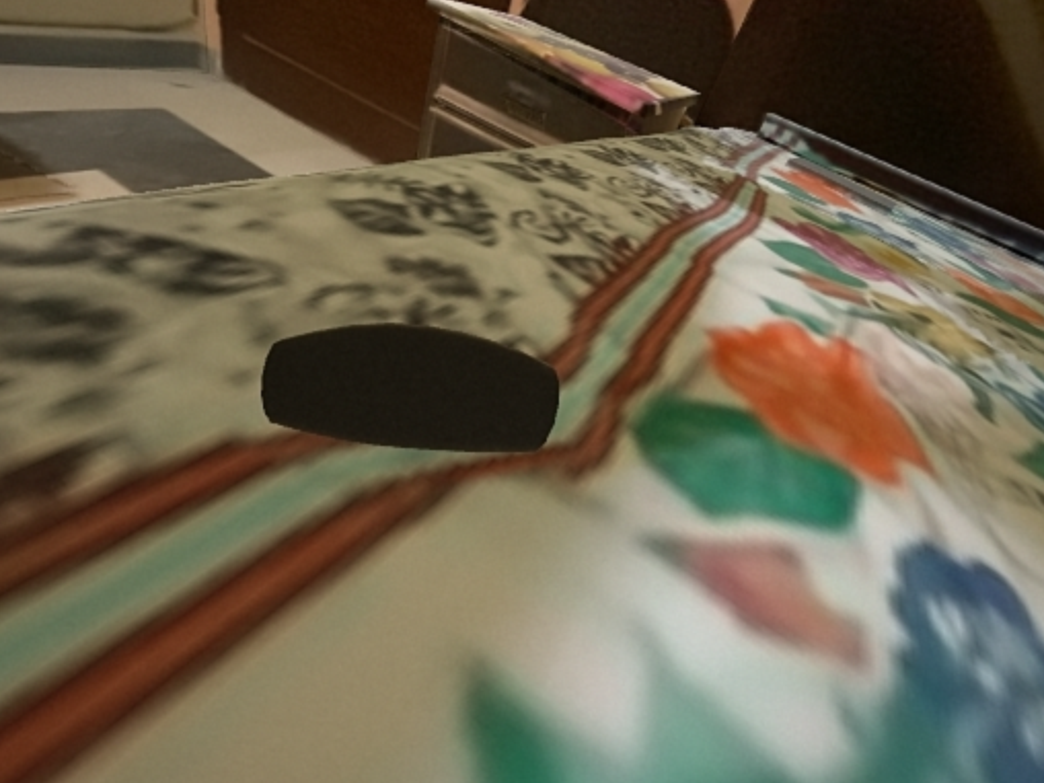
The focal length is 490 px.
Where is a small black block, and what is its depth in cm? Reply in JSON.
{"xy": [469, 399], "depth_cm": 11.3}
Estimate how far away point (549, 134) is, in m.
0.797
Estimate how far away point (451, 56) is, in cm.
81.9
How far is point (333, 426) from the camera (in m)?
0.109
